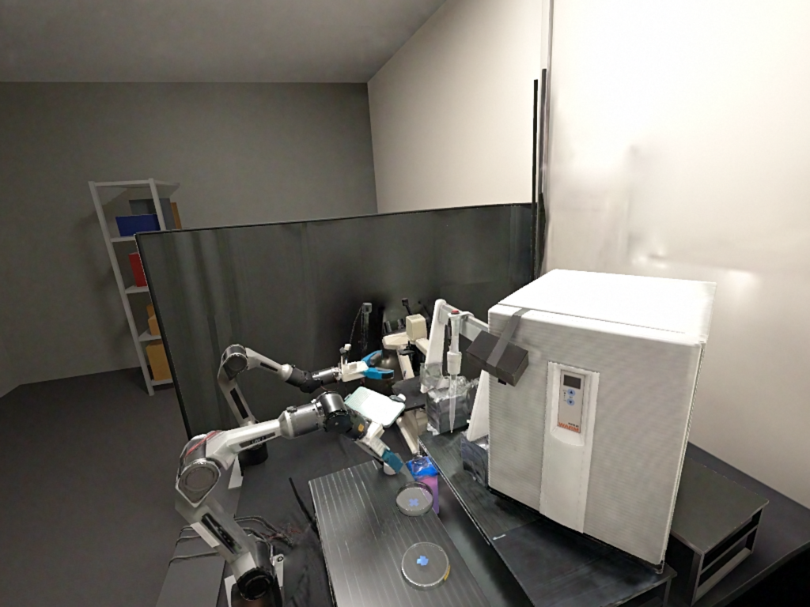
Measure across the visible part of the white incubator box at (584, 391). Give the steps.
Real span ≈ 54.8 cm
Opposite edges: (558, 526), (608, 273)
Span in pixels = √((608 − 558)² + (526 − 273)²) = 258 px
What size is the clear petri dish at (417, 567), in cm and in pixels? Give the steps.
Real span ≈ 9.2 cm
Opposite edges: (425, 541), (425, 591)
Span in pixels = 591 − 541 = 50 px
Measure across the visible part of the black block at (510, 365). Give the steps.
Real span ≈ 7.2 cm
Opposite edges: (503, 380), (521, 347)
Span in pixels = √((521 − 503)² + (380 − 347)²) = 38 px
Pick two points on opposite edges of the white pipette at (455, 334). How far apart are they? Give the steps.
Real span ≈ 14.8 cm
Opposite edges: (447, 365), (462, 312)
Span in pixels = √((462 − 447)² + (365 − 312)²) = 55 px
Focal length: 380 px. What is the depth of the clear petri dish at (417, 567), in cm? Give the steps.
Depth = focal length × real span / span in pixels = 380 × 9.2 / 50 = 69.9 cm
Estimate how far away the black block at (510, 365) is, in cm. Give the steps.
Depth = focal length × real span / span in pixels = 380 × 7.2 / 38 = 72.0 cm
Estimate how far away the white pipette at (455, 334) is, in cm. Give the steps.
Depth = focal length × real span / span in pixels = 380 × 14.8 / 55 = 102.3 cm
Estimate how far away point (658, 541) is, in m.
0.660
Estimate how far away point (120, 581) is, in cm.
169.8
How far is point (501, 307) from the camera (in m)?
0.758
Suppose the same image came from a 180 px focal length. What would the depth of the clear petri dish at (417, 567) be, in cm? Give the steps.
Depth = focal length × real span / span in pixels = 180 × 9.2 / 50 = 33.1 cm
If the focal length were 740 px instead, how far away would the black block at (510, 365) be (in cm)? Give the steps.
Depth = focal length × real span / span in pixels = 740 × 7.2 / 38 = 140.2 cm
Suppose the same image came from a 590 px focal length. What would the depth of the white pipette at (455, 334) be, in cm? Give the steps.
Depth = focal length × real span / span in pixels = 590 × 14.8 / 55 = 158.8 cm
